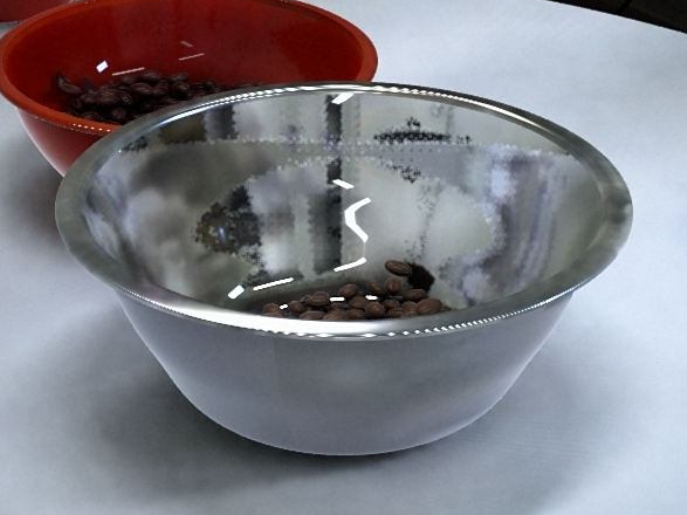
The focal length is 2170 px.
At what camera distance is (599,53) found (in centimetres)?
107.0

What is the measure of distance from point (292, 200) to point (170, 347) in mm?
138

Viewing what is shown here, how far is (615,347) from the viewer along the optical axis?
81.6cm

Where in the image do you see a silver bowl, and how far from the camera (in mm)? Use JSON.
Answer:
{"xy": [241, 220], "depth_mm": 835}

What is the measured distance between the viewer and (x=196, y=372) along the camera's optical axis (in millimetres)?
721

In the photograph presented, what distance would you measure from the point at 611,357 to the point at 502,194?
7.4 centimetres

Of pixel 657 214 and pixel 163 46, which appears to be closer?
pixel 657 214

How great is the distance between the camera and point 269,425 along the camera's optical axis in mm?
728

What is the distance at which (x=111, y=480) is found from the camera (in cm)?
73.4

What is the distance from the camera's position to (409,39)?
3.559 ft

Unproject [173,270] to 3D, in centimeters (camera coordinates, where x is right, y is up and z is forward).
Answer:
(-6.3, -0.5, 81.0)

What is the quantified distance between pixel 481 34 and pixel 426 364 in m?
0.421

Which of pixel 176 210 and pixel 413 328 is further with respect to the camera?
pixel 176 210

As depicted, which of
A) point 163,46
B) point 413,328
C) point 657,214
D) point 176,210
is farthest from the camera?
point 163,46

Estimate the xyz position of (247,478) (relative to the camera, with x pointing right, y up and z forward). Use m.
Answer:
(-0.033, -0.075, 0.736)

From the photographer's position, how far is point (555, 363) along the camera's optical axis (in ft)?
2.640

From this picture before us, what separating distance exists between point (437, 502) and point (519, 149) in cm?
15.6

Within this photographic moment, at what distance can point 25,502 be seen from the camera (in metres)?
0.722
